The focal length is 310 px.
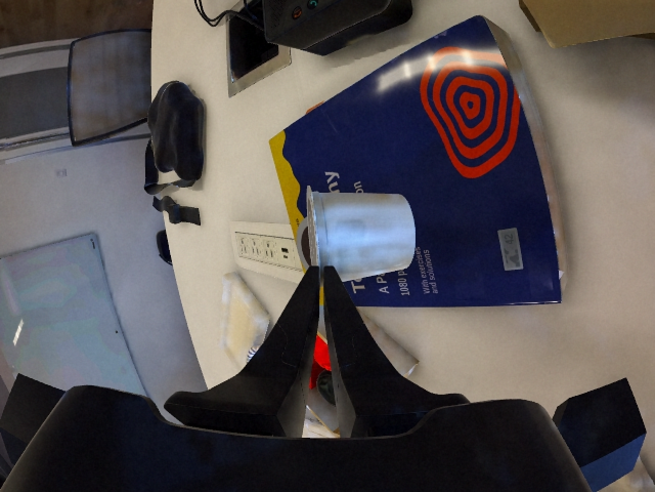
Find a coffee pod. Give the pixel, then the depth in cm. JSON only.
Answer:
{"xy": [344, 219], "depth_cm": 12.9}

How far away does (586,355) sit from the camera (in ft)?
0.57

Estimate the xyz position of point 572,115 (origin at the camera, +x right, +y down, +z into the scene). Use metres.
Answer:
(0.164, -0.088, 0.154)

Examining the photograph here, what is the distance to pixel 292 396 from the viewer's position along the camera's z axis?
7.6cm

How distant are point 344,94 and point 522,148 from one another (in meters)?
0.14

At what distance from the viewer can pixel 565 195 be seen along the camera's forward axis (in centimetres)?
17.2

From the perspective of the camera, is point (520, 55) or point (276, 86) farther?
point (276, 86)

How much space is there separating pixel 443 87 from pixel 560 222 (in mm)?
116

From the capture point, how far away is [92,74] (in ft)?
2.83

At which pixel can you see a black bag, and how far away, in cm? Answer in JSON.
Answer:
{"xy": [166, 126], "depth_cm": 53.9}

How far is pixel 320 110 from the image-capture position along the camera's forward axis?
25.5 cm

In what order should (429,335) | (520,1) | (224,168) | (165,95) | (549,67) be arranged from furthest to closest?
(165,95), (224,168), (429,335), (549,67), (520,1)

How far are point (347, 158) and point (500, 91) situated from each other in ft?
0.43

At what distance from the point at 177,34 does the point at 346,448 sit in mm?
829

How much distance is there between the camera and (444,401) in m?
0.06

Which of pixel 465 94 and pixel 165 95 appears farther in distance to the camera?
pixel 165 95

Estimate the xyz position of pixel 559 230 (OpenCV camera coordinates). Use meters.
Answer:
(0.146, -0.010, 0.161)

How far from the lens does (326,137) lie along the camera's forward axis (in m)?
0.26

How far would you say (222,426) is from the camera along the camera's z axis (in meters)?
0.07
